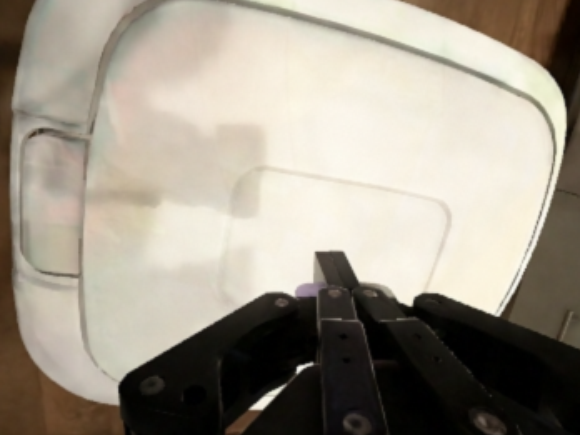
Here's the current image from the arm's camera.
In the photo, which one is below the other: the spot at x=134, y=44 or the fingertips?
The fingertips.
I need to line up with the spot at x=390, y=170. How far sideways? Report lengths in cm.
5.1 cm to the right.
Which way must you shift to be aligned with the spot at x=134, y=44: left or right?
Left.
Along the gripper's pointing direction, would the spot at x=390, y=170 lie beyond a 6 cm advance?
Yes.
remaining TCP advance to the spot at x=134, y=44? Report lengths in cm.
Approx. 5.4 cm.
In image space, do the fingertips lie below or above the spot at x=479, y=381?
Above.
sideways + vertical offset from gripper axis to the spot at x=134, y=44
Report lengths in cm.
9.5 cm to the left, then 10.3 cm up.
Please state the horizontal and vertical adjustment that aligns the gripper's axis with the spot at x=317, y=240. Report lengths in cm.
0.5 cm to the right, then 1.2 cm down.
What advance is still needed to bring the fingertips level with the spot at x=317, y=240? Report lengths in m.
Approx. 0.069 m.
